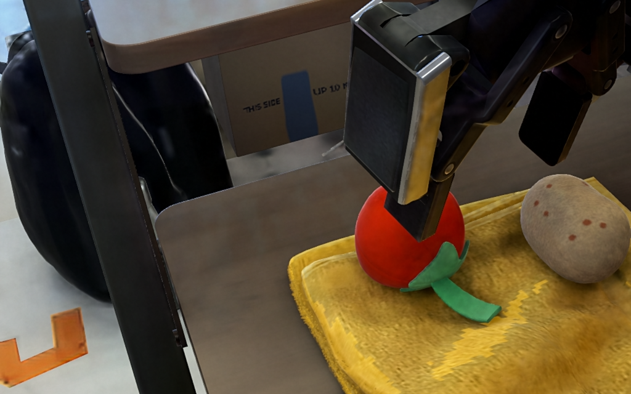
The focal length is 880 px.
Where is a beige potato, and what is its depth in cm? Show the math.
Location: (582, 217)
Edges: (525, 194), (622, 263)
Size in the image = √((622 − 525)² + (263 − 194)²) = 119 px
Physical size ≈ 5.6 cm
Depth = focal length × physical size ÷ size in the image = 880 × 5.6 ÷ 119 = 41.4 cm
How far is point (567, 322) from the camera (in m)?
0.380
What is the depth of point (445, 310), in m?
0.414
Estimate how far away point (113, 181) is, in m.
0.496
